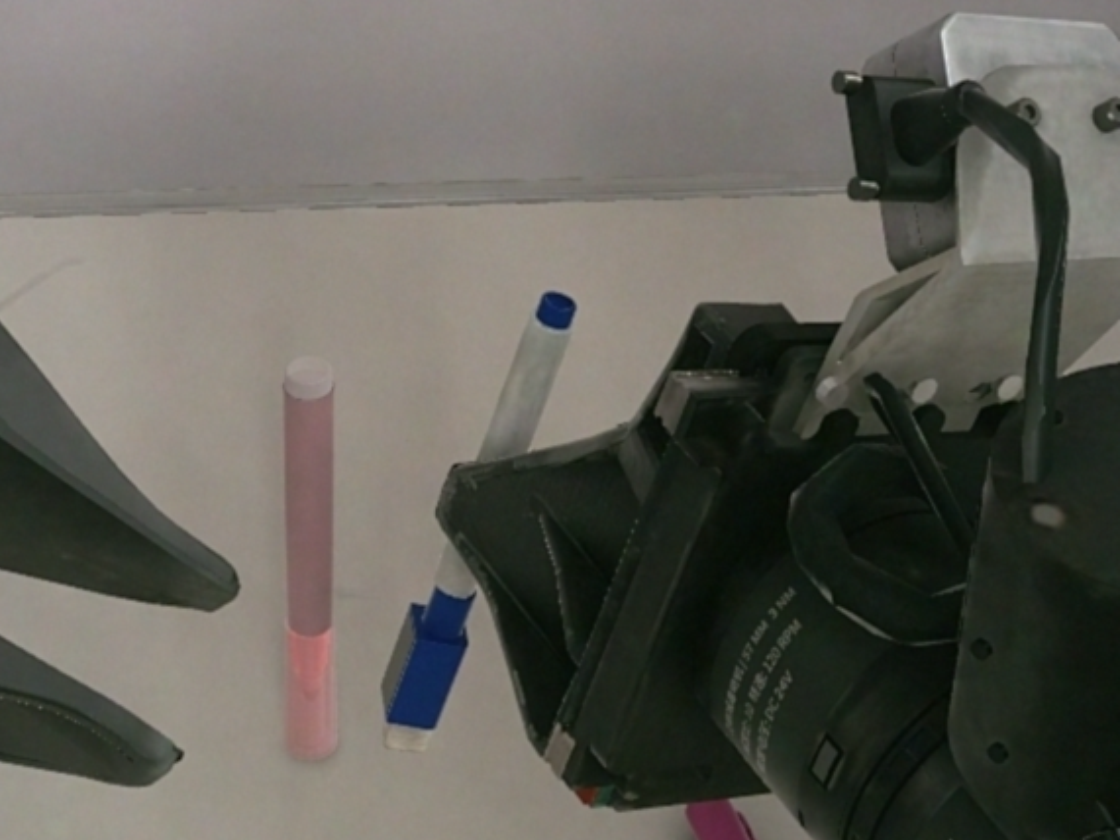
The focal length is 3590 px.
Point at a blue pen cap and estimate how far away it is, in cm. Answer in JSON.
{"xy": [438, 640], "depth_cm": 75.0}
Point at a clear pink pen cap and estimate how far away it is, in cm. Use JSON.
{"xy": [301, 660], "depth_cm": 88.0}
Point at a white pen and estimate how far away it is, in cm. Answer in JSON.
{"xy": [518, 403], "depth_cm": 72.0}
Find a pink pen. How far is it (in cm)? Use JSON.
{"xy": [305, 403], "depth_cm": 82.8}
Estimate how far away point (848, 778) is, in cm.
60.4
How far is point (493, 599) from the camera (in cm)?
71.0
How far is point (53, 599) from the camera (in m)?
0.948
